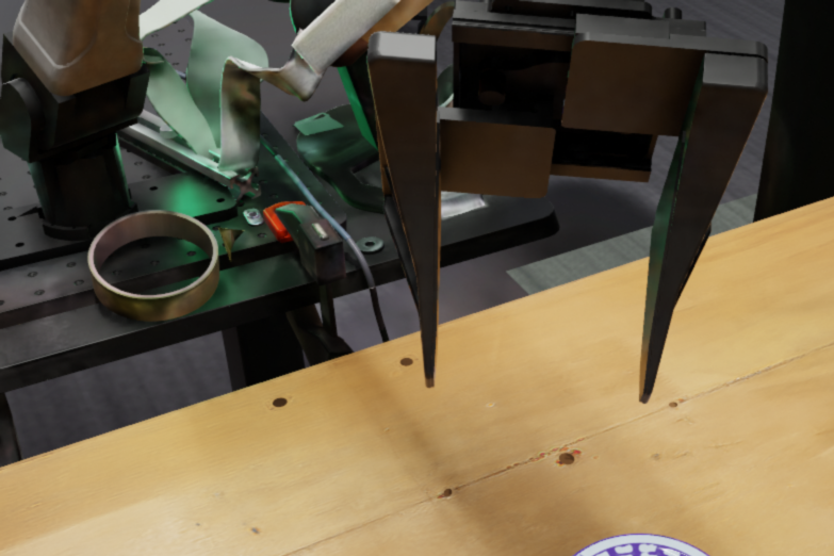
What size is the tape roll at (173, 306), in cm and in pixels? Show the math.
Real size ≈ 8.3 cm
Edges: (88, 265), (219, 265)
Size in the image = 219 − 88 = 131 px
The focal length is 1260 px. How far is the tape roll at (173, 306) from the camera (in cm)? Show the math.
Depth = focal length × real size / size in the image = 1260 × 8.3 / 131 = 79.8 cm
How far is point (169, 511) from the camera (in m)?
0.661
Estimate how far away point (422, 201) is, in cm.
41.3
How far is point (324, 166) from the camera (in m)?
0.995
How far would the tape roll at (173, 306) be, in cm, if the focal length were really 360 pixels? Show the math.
Depth = focal length × real size / size in the image = 360 × 8.3 / 131 = 22.8 cm
